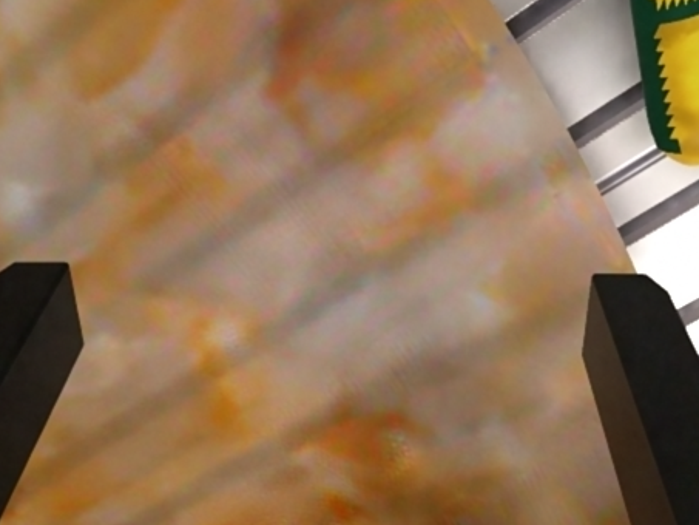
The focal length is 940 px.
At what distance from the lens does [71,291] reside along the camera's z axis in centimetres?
14.8

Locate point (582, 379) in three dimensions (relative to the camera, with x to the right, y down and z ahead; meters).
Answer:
(0.075, 0.037, 0.298)

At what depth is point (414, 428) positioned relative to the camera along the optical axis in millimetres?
334

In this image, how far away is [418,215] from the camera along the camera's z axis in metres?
0.306

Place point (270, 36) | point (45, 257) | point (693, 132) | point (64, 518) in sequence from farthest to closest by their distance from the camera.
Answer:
point (64, 518) → point (45, 257) → point (270, 36) → point (693, 132)

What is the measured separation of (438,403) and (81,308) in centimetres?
13.1

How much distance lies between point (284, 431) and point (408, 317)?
7.1 centimetres

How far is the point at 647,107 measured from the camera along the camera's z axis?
0.273 metres

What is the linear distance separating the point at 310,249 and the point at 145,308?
6.5cm

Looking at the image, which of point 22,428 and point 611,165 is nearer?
point 22,428

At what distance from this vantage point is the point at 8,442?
123mm

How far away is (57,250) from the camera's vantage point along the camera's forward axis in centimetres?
32.7

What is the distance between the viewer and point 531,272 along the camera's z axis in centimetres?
30.0

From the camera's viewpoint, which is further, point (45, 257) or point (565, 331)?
point (45, 257)

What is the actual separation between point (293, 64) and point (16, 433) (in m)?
0.185

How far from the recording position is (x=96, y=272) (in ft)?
1.083

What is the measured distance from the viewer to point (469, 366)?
317 mm

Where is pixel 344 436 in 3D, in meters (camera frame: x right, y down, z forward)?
(-0.002, 0.064, 0.347)

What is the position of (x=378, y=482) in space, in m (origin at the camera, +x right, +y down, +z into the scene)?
(0.011, 0.082, 0.350)

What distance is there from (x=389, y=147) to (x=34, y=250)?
128 mm

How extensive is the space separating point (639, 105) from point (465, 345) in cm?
9.6

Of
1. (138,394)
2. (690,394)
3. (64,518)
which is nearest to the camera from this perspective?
(690,394)

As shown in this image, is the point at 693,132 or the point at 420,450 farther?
the point at 420,450
